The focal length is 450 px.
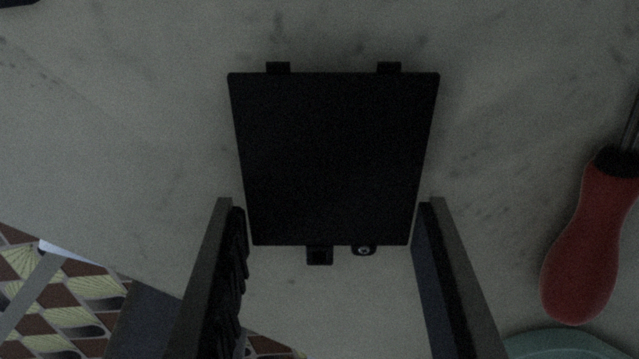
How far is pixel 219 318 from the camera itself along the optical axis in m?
0.094

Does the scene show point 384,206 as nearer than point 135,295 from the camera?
Yes

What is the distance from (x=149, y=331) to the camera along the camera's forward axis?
0.487m

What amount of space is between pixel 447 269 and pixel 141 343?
0.459m

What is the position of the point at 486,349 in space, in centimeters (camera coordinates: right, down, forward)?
(3.2, 3.2, 8.5)

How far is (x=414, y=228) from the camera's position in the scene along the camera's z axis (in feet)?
0.405

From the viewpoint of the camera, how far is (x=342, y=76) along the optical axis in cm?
9.2

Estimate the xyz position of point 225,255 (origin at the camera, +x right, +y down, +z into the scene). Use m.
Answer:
(-0.022, 0.018, 0.103)

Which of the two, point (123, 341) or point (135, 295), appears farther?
point (135, 295)

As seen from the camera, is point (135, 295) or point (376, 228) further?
point (135, 295)

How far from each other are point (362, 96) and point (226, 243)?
4.7 centimetres

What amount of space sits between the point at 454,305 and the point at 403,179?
0.107ft

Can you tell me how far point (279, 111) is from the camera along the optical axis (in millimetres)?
98

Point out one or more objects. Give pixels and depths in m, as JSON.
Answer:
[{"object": "black battery cover", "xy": [362, 177], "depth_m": 0.111}, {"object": "red handled screwdriver", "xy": [575, 271], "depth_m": 0.144}]

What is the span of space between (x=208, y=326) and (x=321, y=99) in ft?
0.171

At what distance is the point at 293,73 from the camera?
0.092 meters

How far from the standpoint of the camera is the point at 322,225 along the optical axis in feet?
0.401

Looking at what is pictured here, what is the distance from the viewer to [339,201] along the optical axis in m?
0.116
